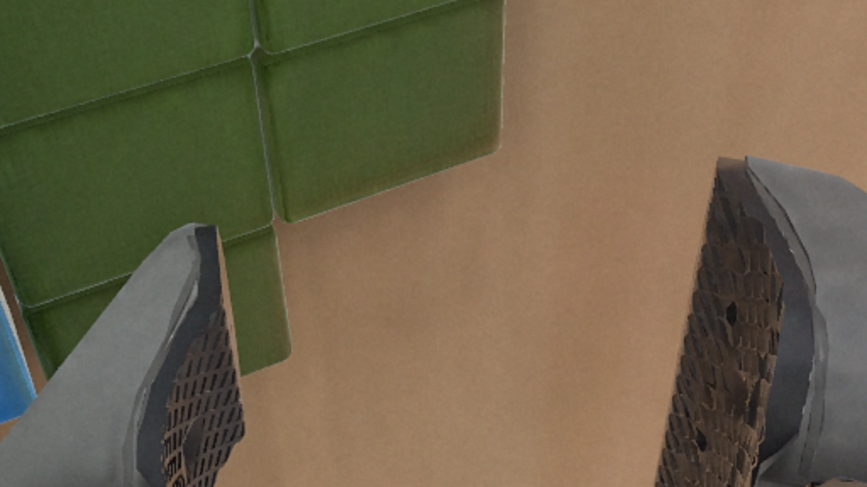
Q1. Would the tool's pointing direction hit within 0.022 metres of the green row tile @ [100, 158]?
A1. No

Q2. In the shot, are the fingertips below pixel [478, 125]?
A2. Yes.

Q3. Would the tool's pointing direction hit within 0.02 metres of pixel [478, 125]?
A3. Yes

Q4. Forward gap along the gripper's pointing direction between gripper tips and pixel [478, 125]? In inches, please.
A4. Close to 1.4 inches.

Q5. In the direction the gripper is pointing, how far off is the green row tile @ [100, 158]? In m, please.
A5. Roughly 0.008 metres ahead of the tips.

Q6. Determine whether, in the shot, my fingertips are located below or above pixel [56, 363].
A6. In the shot, the fingertips are above pixel [56, 363].

